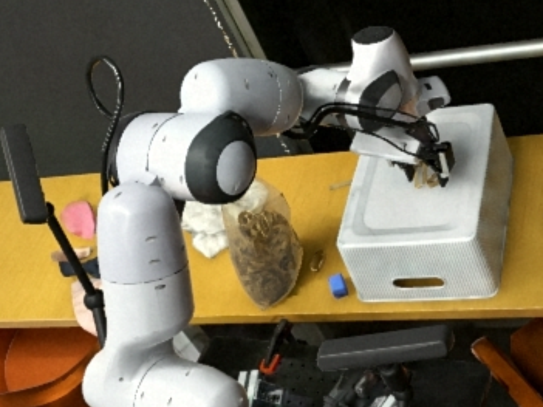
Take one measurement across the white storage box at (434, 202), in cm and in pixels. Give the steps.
Actual span ≈ 33.0 cm
Edges: (346, 202), (510, 202)
Span in pixels = 510 - 346 = 164 px
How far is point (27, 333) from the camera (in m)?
2.386
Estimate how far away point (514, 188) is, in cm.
185.9
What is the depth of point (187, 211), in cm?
199.4
